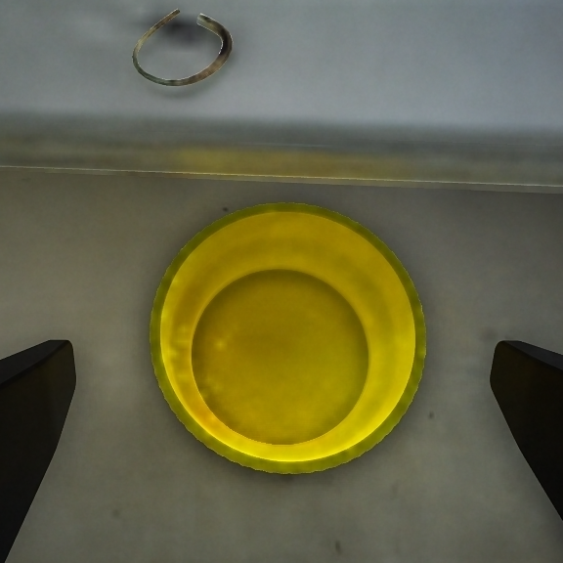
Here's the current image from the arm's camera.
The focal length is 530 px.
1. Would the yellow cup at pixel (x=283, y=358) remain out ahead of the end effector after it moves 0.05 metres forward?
no
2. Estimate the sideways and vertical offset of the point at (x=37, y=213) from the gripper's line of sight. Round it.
left: 0.07 metres; up: 0.02 metres
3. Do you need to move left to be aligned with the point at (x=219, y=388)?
yes
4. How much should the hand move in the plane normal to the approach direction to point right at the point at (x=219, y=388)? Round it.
left: 0.01 metres; down: 0.02 metres
